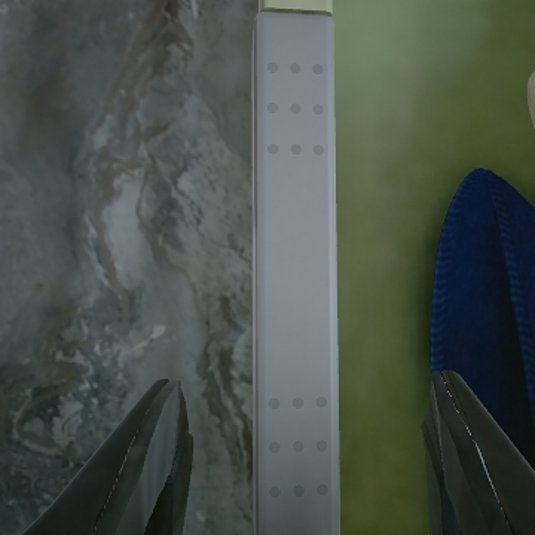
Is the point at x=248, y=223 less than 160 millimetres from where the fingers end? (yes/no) yes
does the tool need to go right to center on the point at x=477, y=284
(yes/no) yes
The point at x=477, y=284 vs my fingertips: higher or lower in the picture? higher
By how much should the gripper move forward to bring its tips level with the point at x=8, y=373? 42 millimetres
